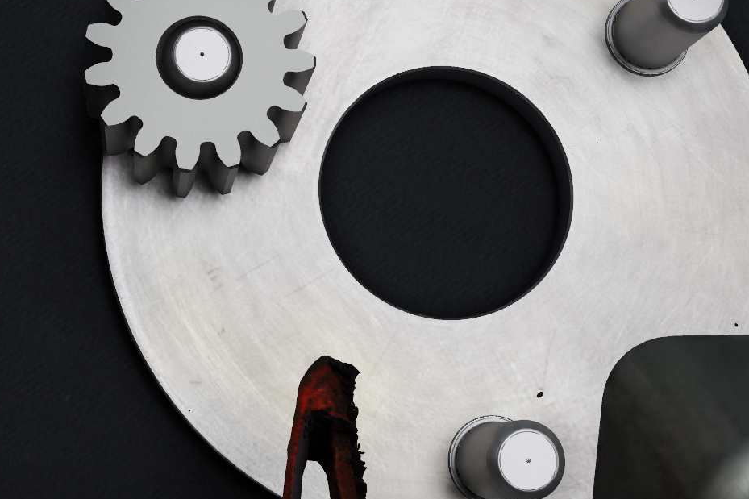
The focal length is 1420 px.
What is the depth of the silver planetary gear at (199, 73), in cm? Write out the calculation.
Real size ≈ 4.1 cm
Opposite edges: (98, 23), (298, 123)
Apparent size = √((298 − 98)² + (123 − 23)²) = 224 px
Distance from the camera = focal length × real size / apparent size = 1420 × 4.1 / 224 = 26.0 cm
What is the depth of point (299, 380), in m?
0.274
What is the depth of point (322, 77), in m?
0.284
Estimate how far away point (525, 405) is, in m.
0.277
